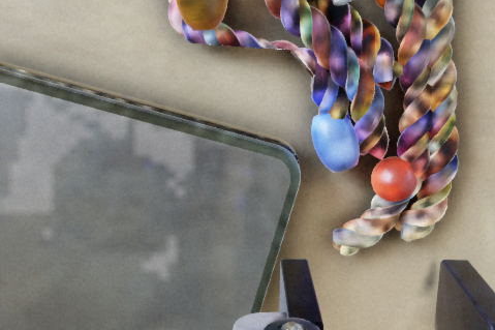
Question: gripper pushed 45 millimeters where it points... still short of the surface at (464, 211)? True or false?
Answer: true

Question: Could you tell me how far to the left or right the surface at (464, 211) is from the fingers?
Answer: right 46 millimeters

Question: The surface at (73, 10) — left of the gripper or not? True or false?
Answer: true

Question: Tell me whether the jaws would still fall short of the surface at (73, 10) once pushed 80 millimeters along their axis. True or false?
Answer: false

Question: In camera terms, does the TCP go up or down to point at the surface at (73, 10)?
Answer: up

